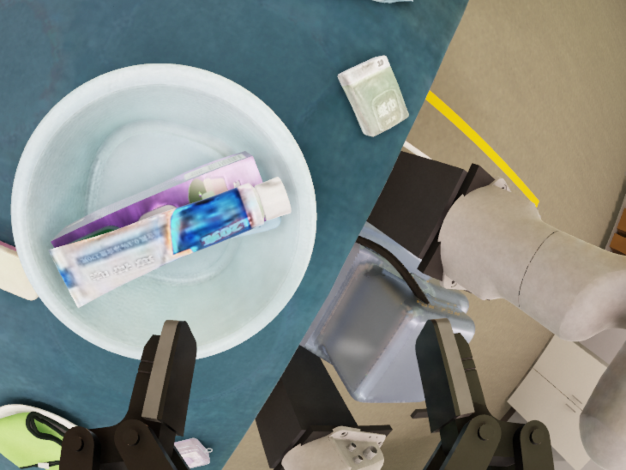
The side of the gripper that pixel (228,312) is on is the left.
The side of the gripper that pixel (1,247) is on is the left.
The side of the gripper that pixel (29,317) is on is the left.
